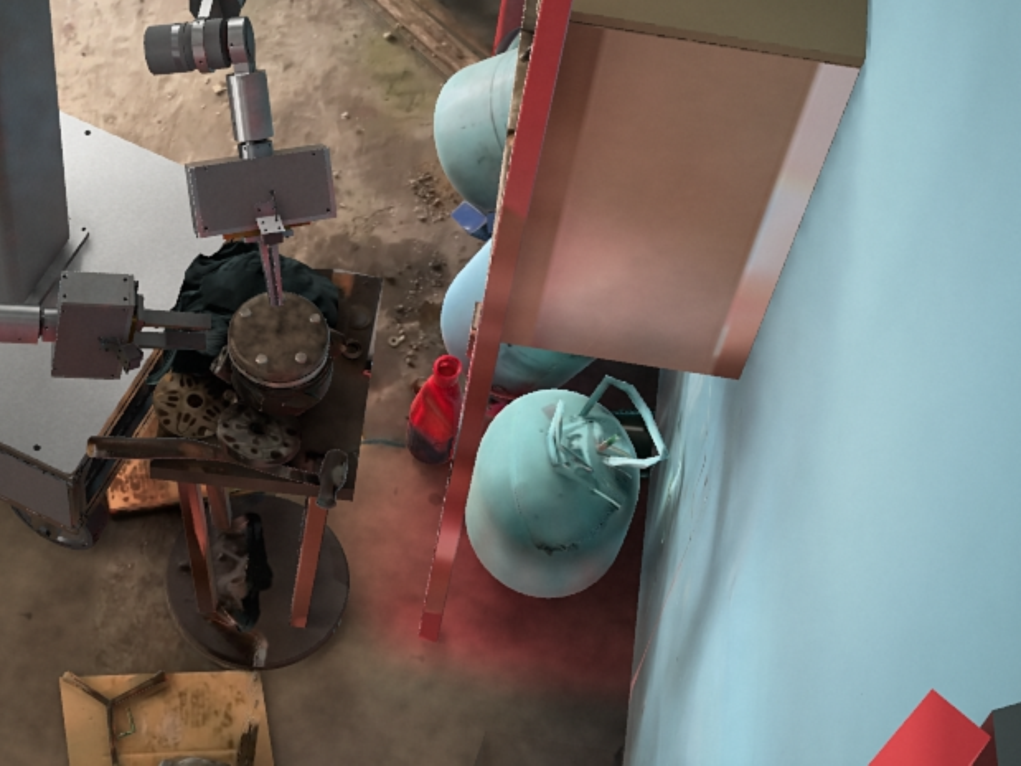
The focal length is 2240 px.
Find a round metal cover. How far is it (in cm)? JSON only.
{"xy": [276, 332], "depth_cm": 267.2}
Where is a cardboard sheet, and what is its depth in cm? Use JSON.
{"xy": [170, 715], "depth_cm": 319.7}
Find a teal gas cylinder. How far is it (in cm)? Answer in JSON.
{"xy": [533, 497], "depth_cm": 308.0}
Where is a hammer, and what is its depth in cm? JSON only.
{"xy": [149, 448], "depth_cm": 270.1}
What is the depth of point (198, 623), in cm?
326.5
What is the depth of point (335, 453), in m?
2.715
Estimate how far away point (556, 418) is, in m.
3.052
